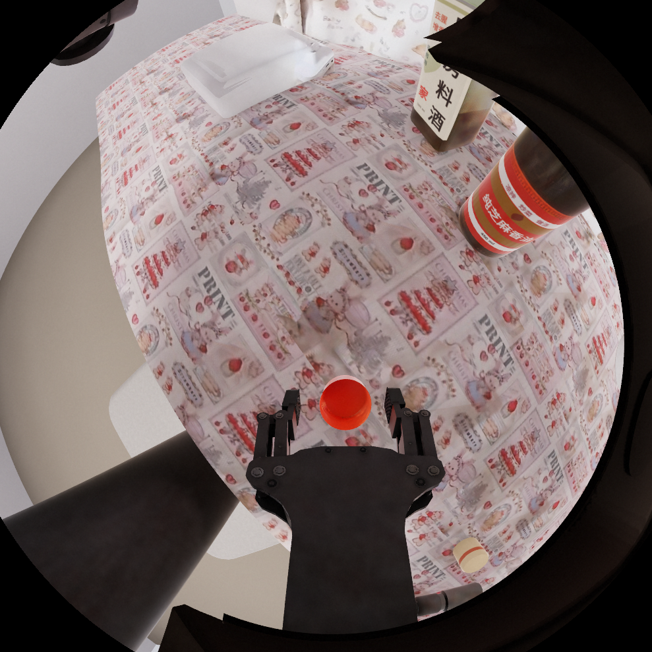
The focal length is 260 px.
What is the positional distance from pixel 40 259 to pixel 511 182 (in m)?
1.813

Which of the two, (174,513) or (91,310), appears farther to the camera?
(91,310)

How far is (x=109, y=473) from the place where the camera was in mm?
153

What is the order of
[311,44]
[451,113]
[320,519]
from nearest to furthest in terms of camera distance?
1. [320,519]
2. [451,113]
3. [311,44]

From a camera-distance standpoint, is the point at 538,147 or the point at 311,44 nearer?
the point at 538,147

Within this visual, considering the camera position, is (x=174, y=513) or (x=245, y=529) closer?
(x=174, y=513)

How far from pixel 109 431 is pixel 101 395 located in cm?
13.6

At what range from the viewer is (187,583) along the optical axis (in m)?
0.632

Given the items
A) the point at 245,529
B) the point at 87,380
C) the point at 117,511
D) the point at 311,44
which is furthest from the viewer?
the point at 87,380

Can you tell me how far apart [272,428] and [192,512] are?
0.473 feet

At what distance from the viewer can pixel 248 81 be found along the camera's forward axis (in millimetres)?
208

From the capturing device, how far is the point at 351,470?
105mm

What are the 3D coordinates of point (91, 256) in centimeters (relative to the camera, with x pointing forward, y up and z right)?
(75.5, 28.2, -96.3)

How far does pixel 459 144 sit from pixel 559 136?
0.298 m

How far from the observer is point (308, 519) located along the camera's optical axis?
0.270ft

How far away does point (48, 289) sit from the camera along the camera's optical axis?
0.765 metres

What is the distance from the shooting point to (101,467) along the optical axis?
687mm

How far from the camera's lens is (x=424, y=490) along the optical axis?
0.092 metres

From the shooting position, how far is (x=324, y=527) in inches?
3.12

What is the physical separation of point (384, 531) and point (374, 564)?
0.57 inches

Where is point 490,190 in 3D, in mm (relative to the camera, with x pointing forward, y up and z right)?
(143, 95, 116)

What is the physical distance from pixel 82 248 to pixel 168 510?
3.974 ft

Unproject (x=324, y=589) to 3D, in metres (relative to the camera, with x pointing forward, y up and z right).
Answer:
(0.056, -0.086, -0.001)
